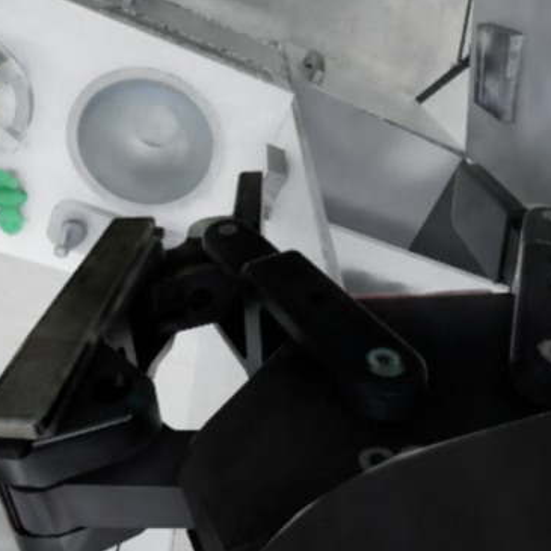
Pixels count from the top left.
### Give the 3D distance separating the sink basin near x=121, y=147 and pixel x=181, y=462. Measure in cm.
They're about 59.4 centimetres apart.

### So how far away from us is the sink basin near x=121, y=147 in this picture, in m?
Roughly 0.622 metres from the viewpoint.

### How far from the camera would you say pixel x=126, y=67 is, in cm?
Around 52.5 centimetres.

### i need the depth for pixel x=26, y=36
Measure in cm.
About 50.6 centimetres.

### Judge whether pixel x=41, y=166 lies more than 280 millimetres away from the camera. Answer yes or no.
Yes

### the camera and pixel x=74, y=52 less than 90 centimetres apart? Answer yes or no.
Yes

